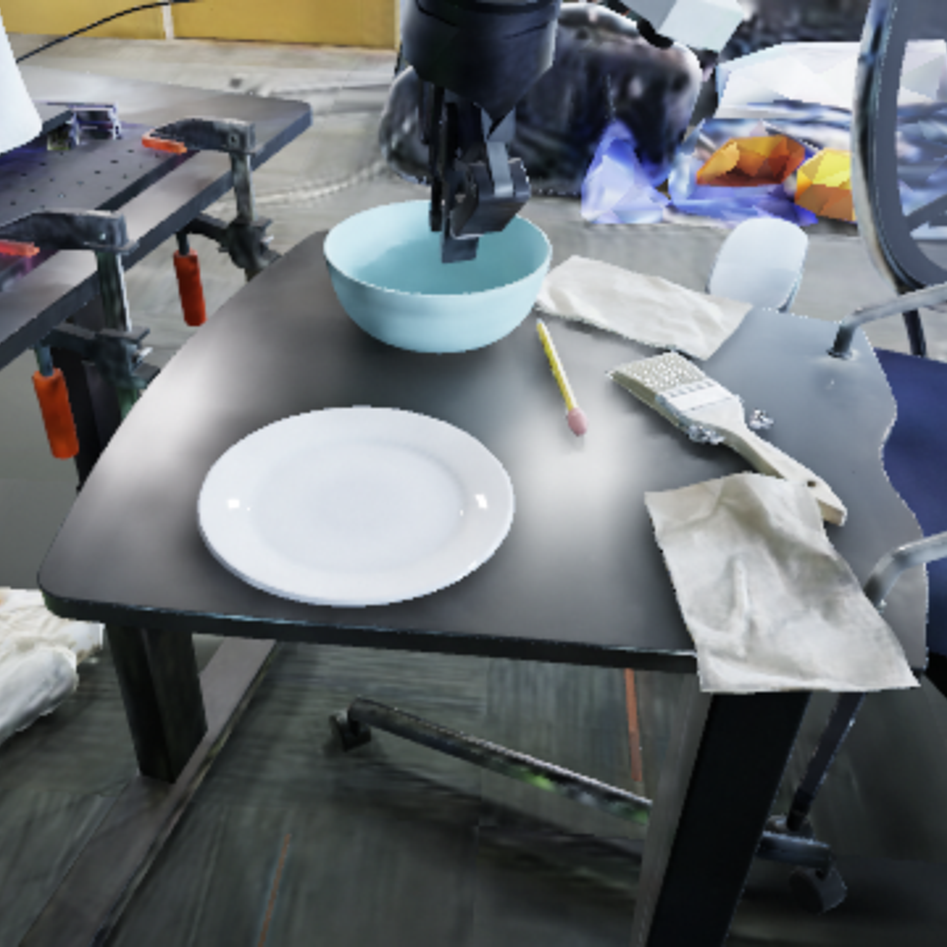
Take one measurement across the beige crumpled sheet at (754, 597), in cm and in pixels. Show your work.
Actual size ~ 10.0 cm
Opposite edges: (684, 618), (852, 568)
Size in pixels = sqrt((852 - 684)**2 + (618 - 568)**2) = 175 px
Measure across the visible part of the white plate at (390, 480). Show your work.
Actual size ~ 18.7 cm
Opposite edges: (197, 506), (512, 506)
Size in pixels = 512 - 197 = 315 px
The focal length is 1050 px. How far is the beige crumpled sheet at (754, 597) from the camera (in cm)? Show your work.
Depth = focal length * actual size / size in pixels = 1050 * 10.0 / 175 = 60.0 cm
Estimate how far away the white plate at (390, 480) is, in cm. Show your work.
Depth = focal length * actual size / size in pixels = 1050 * 18.7 / 315 = 62.3 cm
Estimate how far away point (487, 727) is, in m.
1.390
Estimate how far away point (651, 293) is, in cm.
87.0
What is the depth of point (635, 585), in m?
0.593
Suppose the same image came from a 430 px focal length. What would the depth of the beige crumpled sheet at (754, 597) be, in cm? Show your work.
Depth = focal length * actual size / size in pixels = 430 * 10.0 / 175 = 24.6 cm
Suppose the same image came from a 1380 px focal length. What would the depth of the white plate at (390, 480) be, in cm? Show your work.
Depth = focal length * actual size / size in pixels = 1380 * 18.7 / 315 = 81.9 cm
